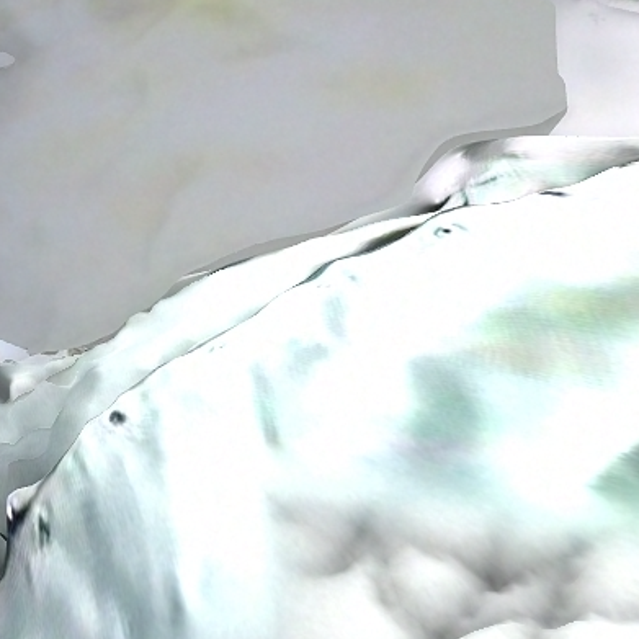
Distance of point (0, 548) from the lens?
A. 0.62 meters B. 1.68 meters C. 2.77 meters D. 1.03 meters
Answer: B
How far off is point (160, 327) from whoever took this picture?
A. 1.76 meters B. 3.65 meters C. 2.54 meters
Answer: A
Point (631, 67) further away than point (160, 468)?
A. Yes B. No
Answer: A
Report the depth value at point (567, 569).
A. 1.46 meters B. 2.49 meters
Answer: A
